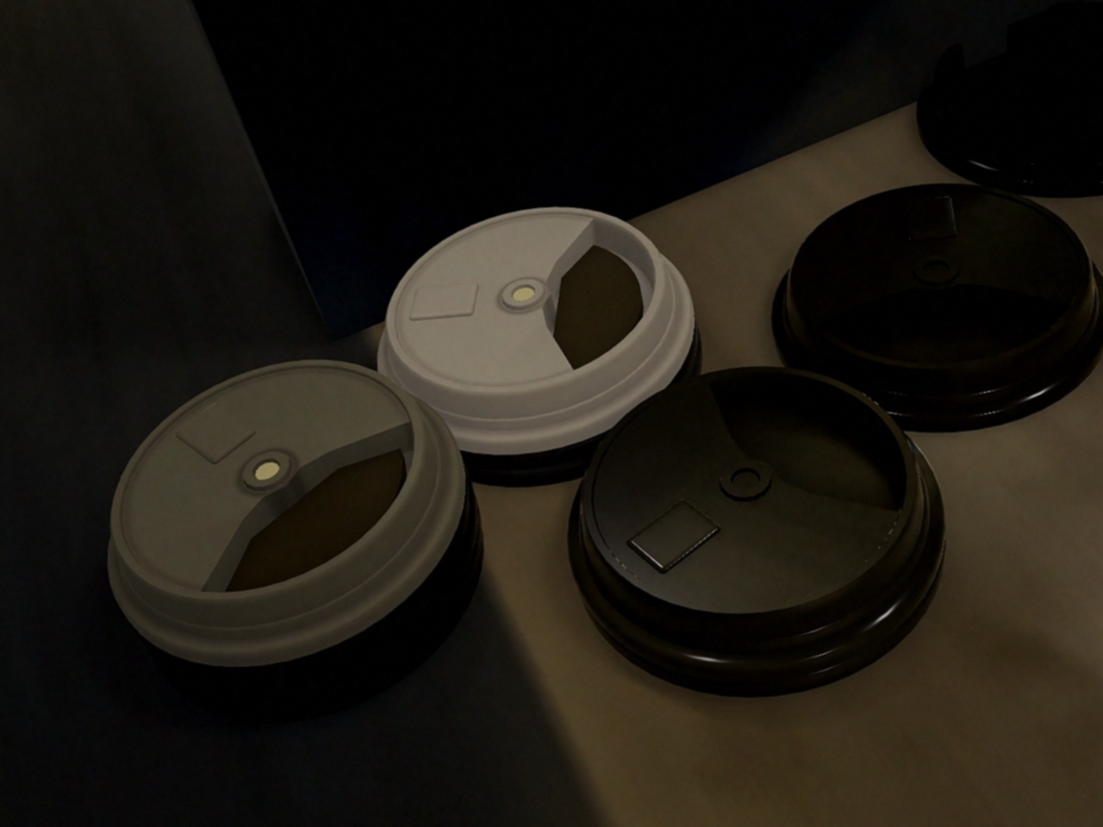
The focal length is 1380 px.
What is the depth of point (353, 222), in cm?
41.6
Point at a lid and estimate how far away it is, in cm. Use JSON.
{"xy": [302, 599], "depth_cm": 31.6}
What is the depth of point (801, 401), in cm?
36.1
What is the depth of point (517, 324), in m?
0.384
